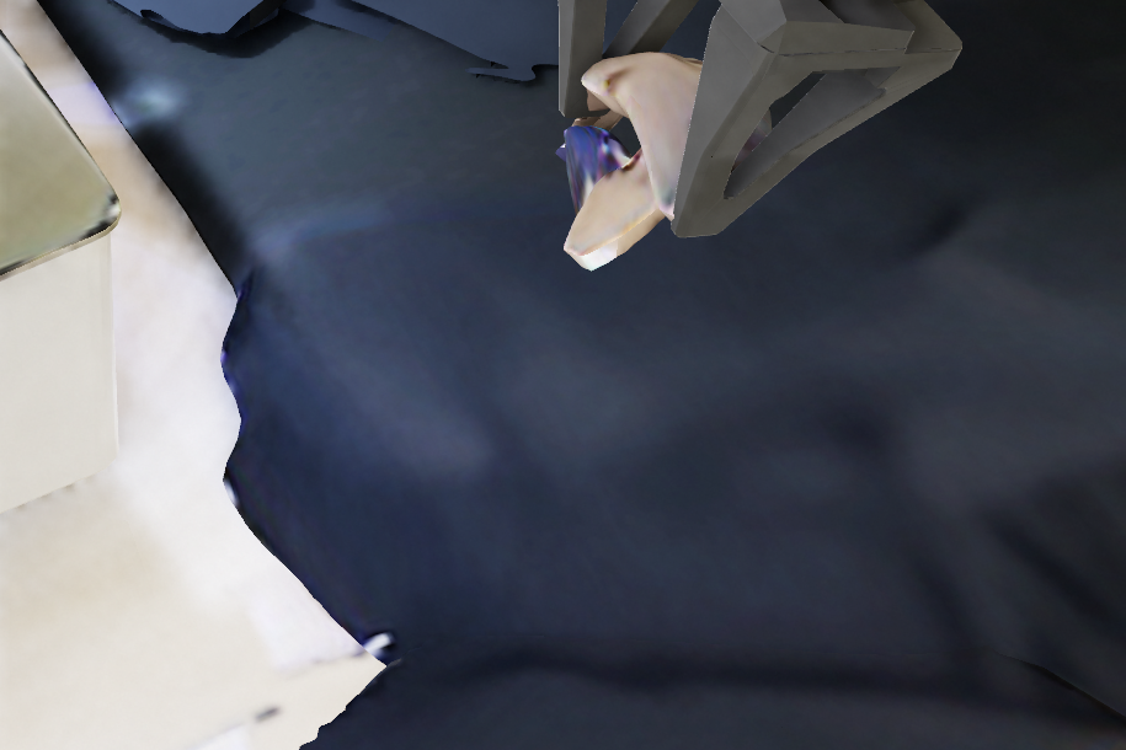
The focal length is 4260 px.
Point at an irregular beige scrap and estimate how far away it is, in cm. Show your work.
Position in the image: (604, 205)
Edge pixels: (600, 266), (639, 53)
Size in the image = sqrt((639 - 600)^2 + (266 - 53)^2) = 217 px
True size: about 5.4 cm
Depth = focal length * true size / size in the image = 4260 * 5.4 / 217 = 106.0 cm
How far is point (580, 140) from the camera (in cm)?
105.5
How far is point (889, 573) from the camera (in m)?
1.097
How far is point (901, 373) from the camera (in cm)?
112.3
